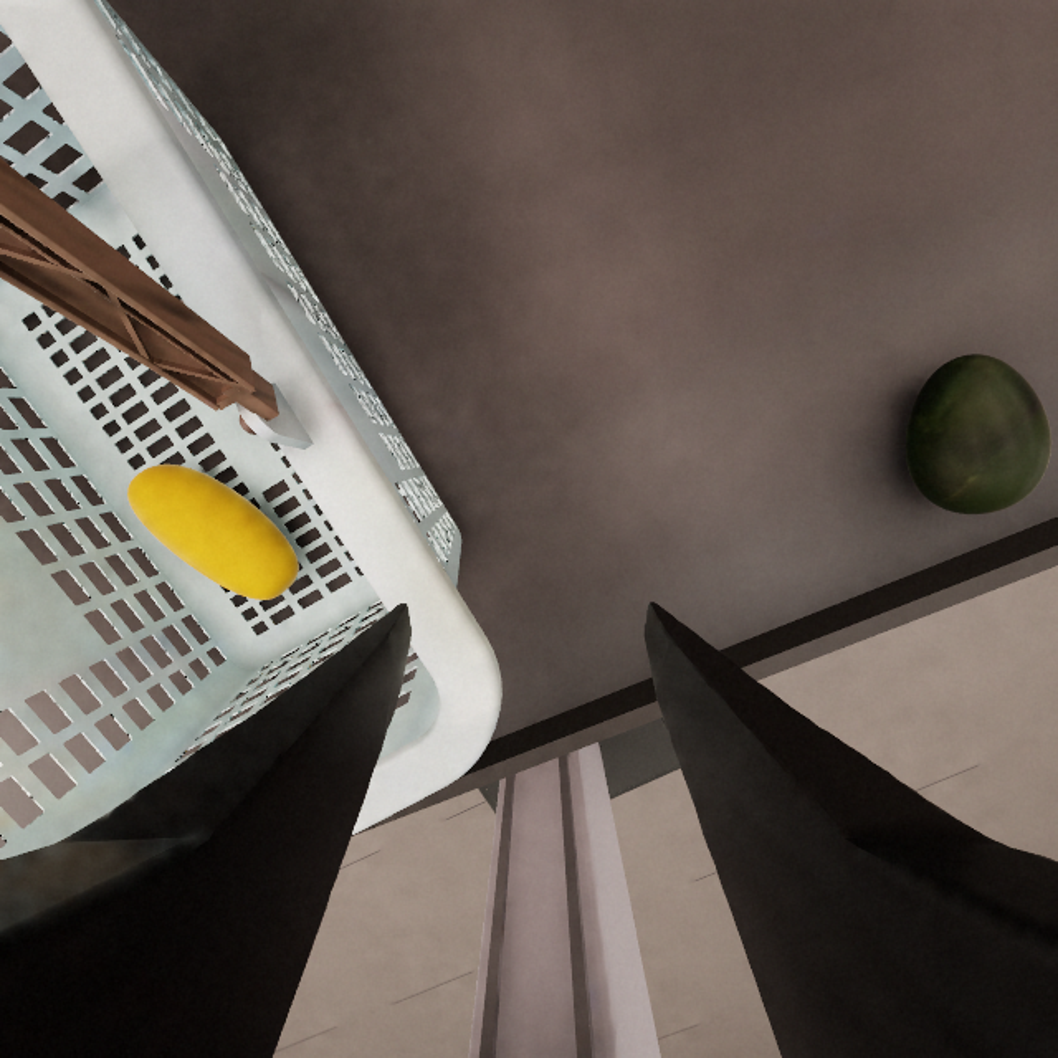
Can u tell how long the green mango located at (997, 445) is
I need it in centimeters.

9.9 cm

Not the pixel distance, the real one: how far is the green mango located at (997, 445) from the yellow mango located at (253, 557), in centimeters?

46.6 cm

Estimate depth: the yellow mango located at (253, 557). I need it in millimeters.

280 mm

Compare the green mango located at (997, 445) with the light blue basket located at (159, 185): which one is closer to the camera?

the light blue basket

